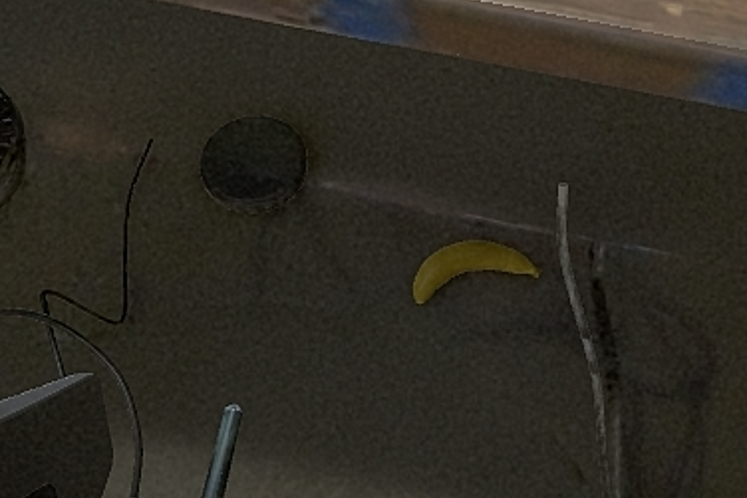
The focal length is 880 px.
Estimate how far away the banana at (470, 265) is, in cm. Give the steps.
Actual span ~ 13.7 cm
Edges: (415, 278), (522, 254)
Span in pixels = sqrt((522 - 415)**2 + (278 - 254)**2) = 110 px
Depth = focal length * actual span / span in pixels = 880 * 13.7 / 110 = 109.6 cm
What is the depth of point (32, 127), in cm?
118.5
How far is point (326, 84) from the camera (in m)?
1.249
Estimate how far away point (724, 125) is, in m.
1.254
